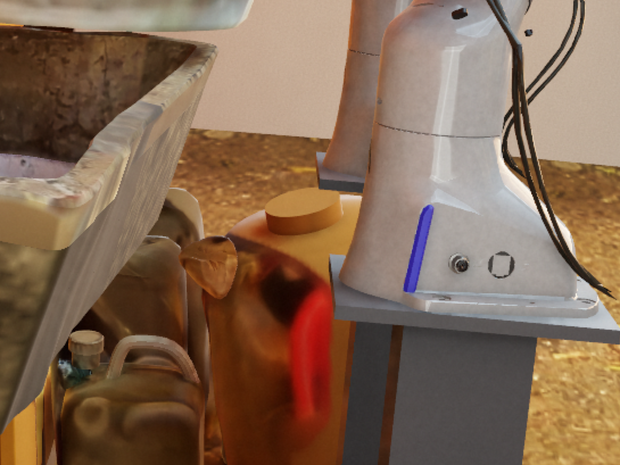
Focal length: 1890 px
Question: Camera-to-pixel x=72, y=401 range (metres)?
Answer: 2.75 meters.

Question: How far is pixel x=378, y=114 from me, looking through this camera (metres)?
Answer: 1.60 meters.

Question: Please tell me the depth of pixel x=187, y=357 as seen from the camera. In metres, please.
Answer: 2.81 meters.

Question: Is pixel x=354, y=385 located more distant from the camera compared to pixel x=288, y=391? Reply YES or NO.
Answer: NO.

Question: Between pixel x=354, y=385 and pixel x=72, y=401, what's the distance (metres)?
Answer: 0.66 meters.

